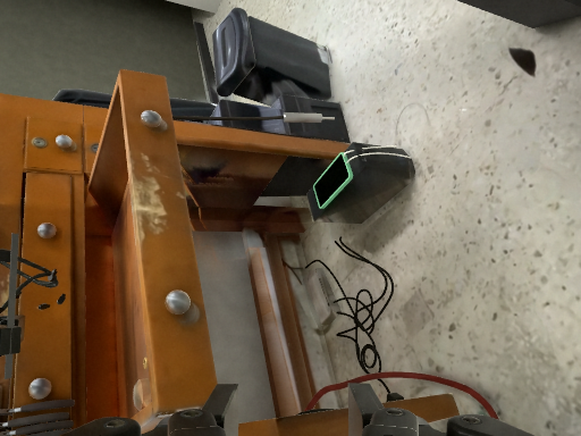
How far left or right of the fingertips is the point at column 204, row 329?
Taken left-right from the claw, the point at column 204, row 329 is located 10.5 cm to the left.
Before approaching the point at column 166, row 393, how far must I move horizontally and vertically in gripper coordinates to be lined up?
To center the point at column 166, row 393 on the tool axis, the gripper moves 13.6 cm to the left and 9.1 cm down.
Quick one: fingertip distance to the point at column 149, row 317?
The point at column 149, row 317 lies roughly 42.2 cm from the fingertips.
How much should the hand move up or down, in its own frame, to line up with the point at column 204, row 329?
The gripper's vertical error to the point at column 204, row 329, expressed in its own frame, is 3.1 cm down.
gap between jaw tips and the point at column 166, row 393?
The point at column 166, row 393 is located 39.3 cm from the end effector's fingertips.
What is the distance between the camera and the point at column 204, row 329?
The point at column 204, row 329 is at a depth of 57.8 cm.
